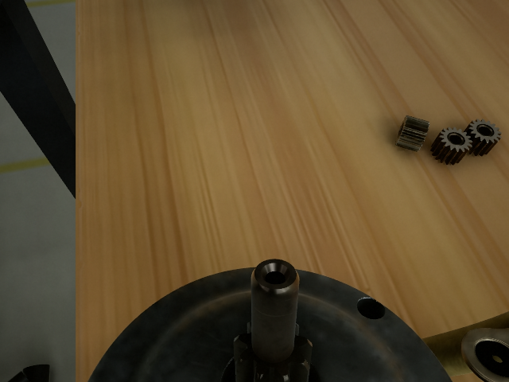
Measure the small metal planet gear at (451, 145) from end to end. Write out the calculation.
Actual size ≈ 2.2 cm
Edges: (440, 162), (462, 130)
Apparent size = √((462 - 440)² + (162 - 130)²) = 39 px
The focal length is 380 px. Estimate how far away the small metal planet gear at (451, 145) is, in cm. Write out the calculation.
Depth = focal length × actual size / apparent size = 380 × 2.2 / 39 = 21.4 cm
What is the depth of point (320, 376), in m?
0.07
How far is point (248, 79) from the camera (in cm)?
25.8
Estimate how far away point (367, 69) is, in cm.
26.7
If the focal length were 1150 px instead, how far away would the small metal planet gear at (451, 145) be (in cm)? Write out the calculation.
Depth = focal length × actual size / apparent size = 1150 × 2.2 / 39 = 64.9 cm
